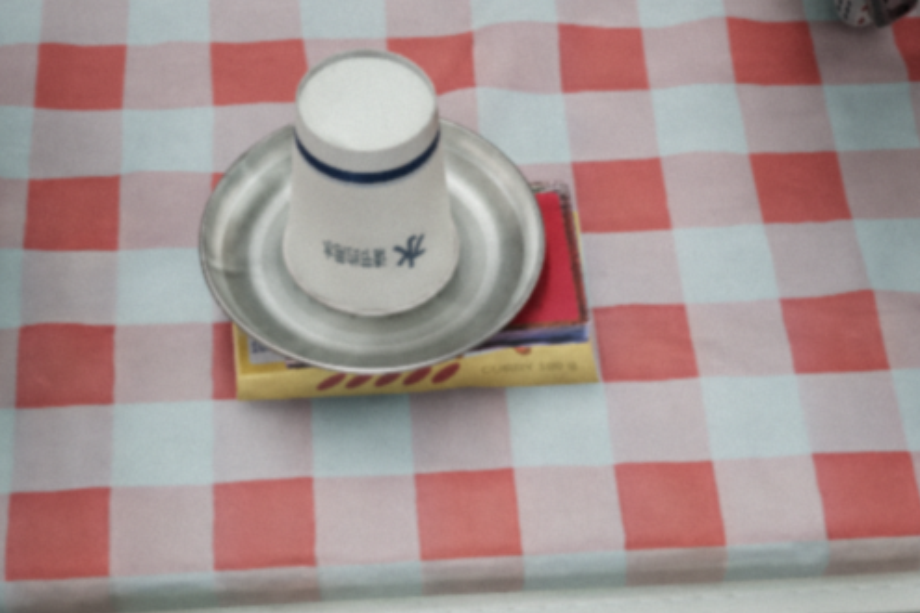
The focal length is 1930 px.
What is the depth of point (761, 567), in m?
0.77
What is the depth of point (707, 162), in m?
0.87
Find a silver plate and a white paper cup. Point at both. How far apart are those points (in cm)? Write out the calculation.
Silver plate: at (512, 244), depth ≈ 79.3 cm
White paper cup: at (385, 233), depth ≈ 74.0 cm
Difference across the image ≈ 5.0 cm
Depth difference = 79.3 - 74.0 = 5.3 cm
Distance = sqrt(difference across the image^2 + depth difference^2) = sqrt(5.0^2 + 5.3^2) = 7.3 cm
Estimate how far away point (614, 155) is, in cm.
87.1
